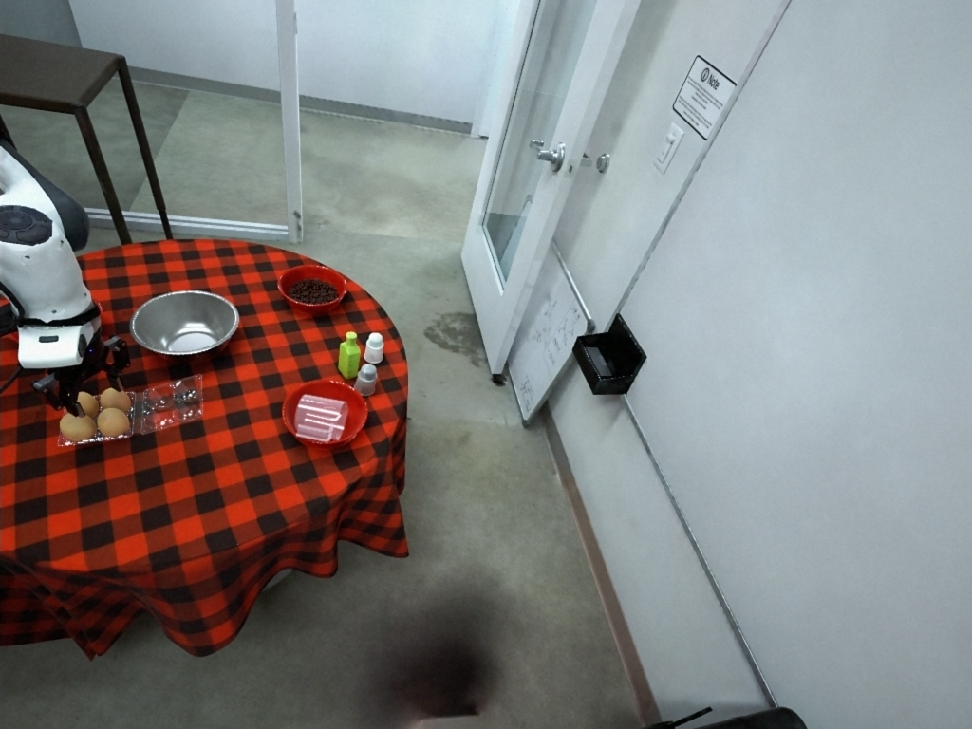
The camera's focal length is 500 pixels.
Estimate the distance that separates the translucent pink container at column 309, row 418 and the metal bowl at column 183, row 316.
approx 426 millimetres

What's the actual width across the red bowl at column 323, row 271?
Maybe 159 millimetres.

Which is at a greater distance from the camera, the red bowl at column 323, row 271 or the egg at column 71, row 422?
The red bowl, by depth.

Taking depth into account, what's the distance between the clear egg carton at column 180, row 393 and the green bottle at column 346, row 364?
321 millimetres

Tell me the distance from the viewpoint to the clear egg carton.
Roughly 973 millimetres.

